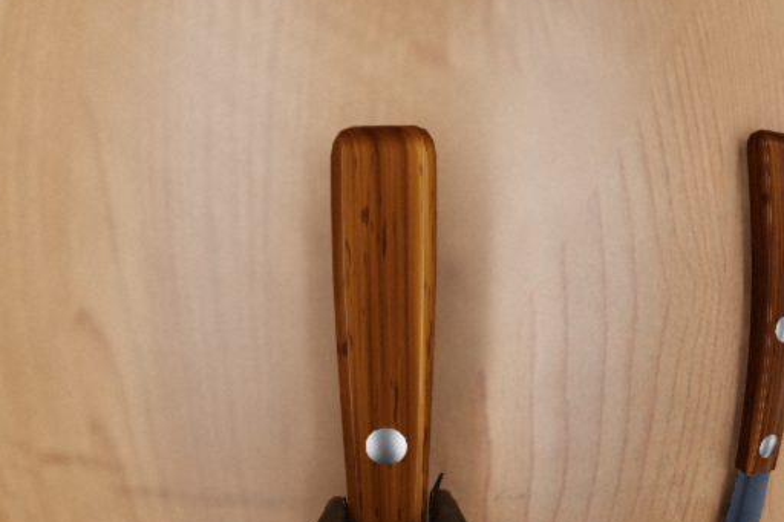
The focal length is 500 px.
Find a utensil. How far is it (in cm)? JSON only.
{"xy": [392, 412], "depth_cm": 8.5}
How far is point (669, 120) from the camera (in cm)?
11.5
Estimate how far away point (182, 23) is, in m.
0.116
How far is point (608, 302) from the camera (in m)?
0.120
